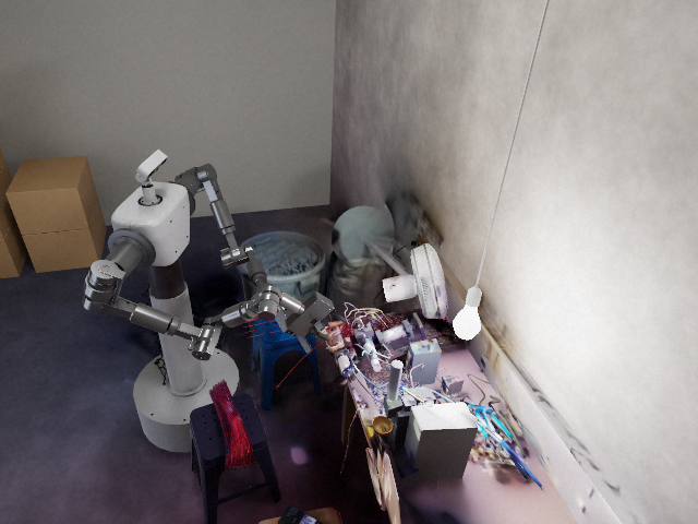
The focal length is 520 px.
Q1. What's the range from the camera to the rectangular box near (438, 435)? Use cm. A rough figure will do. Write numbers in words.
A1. One hundred fifty-six centimetres.

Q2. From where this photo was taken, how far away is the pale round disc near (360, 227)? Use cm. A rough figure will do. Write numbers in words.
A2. Two hundred ninety-nine centimetres.

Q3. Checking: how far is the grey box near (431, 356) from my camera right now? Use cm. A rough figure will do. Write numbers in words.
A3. One hundred ninety-four centimetres.

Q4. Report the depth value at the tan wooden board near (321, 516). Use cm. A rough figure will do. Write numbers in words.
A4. One hundred eighty-seven centimetres.

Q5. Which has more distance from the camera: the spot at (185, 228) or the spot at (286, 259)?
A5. The spot at (286, 259).

